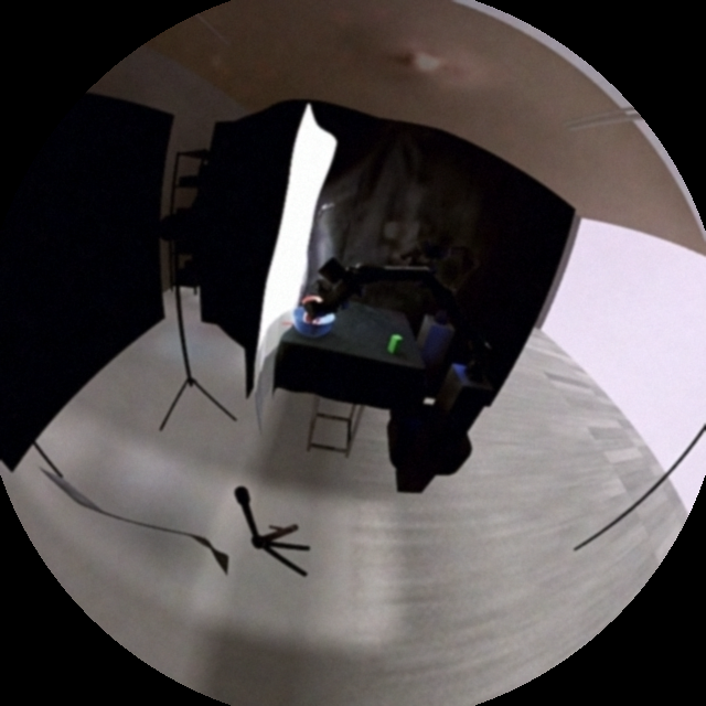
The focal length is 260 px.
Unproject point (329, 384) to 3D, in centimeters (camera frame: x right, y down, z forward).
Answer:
(-8.3, 11.0, 89.2)

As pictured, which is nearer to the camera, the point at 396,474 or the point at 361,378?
the point at 361,378

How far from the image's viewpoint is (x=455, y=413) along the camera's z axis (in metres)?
0.903

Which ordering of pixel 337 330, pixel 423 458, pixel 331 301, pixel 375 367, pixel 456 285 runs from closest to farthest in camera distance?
pixel 331 301 < pixel 375 367 < pixel 337 330 < pixel 423 458 < pixel 456 285

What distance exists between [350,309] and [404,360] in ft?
1.401

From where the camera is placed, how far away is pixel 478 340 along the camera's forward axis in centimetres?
80.0

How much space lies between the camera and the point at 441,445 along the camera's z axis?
100.1 cm

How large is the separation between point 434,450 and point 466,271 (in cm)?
87.9

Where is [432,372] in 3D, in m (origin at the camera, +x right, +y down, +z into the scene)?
(0.455, 0.110, 1.412)

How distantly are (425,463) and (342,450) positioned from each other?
465mm

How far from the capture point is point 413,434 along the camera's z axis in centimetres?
130.2

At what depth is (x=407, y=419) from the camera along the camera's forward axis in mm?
1391

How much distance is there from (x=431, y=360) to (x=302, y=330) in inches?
31.71

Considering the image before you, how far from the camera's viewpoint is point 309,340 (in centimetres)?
87.7

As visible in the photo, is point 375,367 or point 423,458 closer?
point 375,367

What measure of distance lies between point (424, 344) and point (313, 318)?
2.461 feet

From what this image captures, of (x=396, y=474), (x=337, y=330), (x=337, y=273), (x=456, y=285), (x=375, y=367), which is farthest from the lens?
(x=396, y=474)

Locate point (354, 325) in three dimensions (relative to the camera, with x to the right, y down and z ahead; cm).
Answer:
(0.7, -11.1, 105.0)

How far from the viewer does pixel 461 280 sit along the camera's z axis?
47.19 inches

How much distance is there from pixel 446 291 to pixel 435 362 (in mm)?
731

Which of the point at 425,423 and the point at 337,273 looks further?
the point at 425,423

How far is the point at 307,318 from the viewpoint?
0.892m

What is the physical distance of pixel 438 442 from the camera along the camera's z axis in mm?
993
